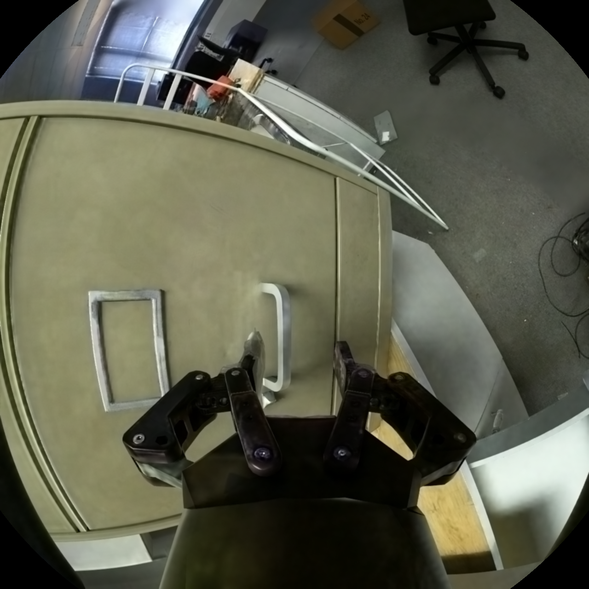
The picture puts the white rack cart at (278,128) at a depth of 0.581 m.
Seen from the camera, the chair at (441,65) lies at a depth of 0.789 m.
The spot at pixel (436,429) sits 0.078 m from the camera.
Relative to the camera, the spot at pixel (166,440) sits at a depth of 0.076 m.
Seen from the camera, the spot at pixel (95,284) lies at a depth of 0.132 m.
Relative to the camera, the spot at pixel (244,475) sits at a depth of 0.065 m.
